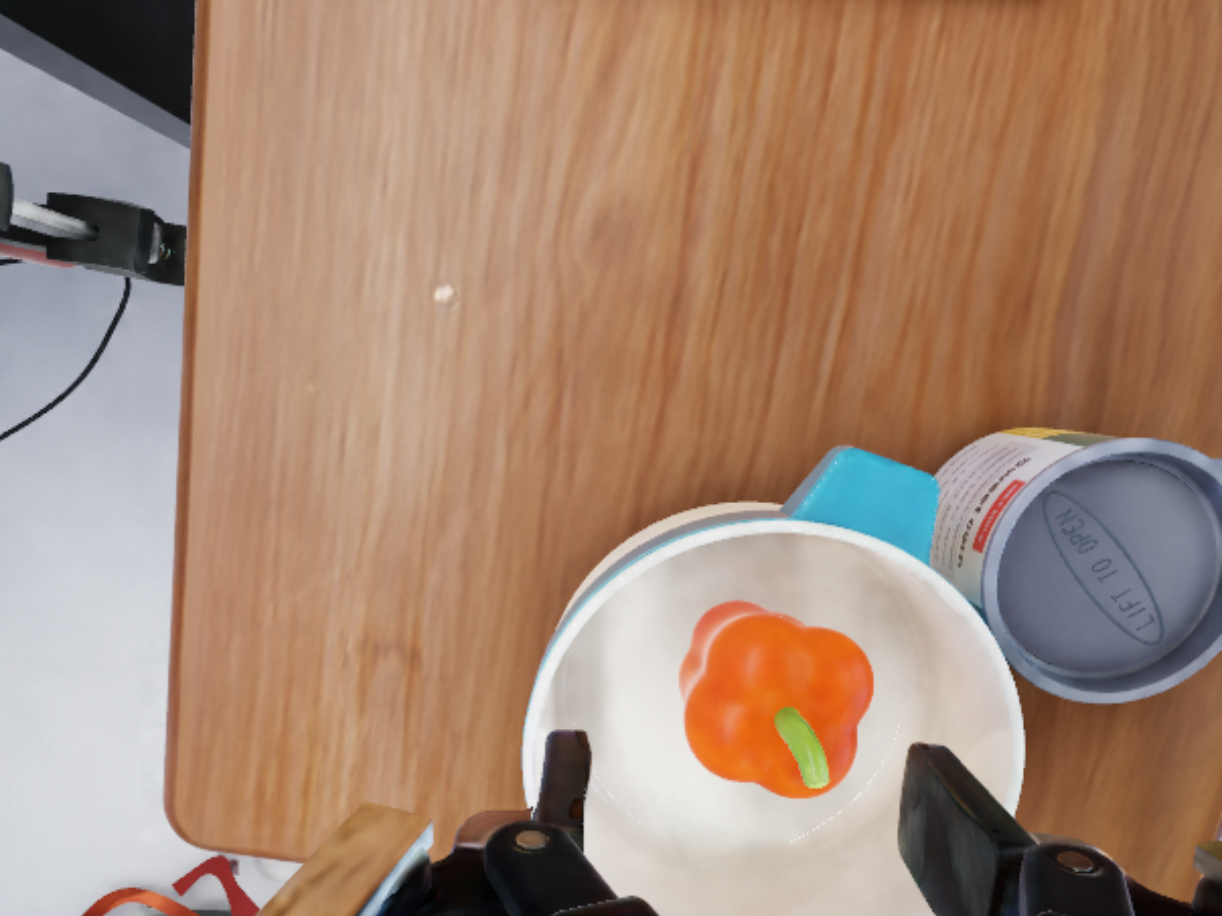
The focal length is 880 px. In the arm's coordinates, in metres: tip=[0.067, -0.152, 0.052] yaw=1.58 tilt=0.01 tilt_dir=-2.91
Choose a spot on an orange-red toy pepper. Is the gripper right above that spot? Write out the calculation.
Orange-red toy pepper: at (752, 671)
Going straight down, the gripper lands at: (688, 624)
Error right in the image ≈ 0.010 m
Error up in the image ≈ 0.004 m
Image right, in the arm's axes = (cos(yaw), sin(yaw)) = (cos(1.58), sin(1.58)) = (-0.009, 1.000)
Image up, in the arm's axes = (-sin(yaw), cos(yaw)) = (-1.000, -0.009)
Move = error right × image right + error up × image up = 0.010 × (-0.009, 1.000) + 0.004 × (-1.000, -0.009) = (-0.004, 0.010) m
Goal = tip + move = (0.067, -0.152) + (-0.004, 0.010) = (0.063, -0.142) m
Length of the move = √((-0.004)² + 0.010²) = 0.011 m
Lined up (within 0.02 m)? 0.011 < 0.02, so yes
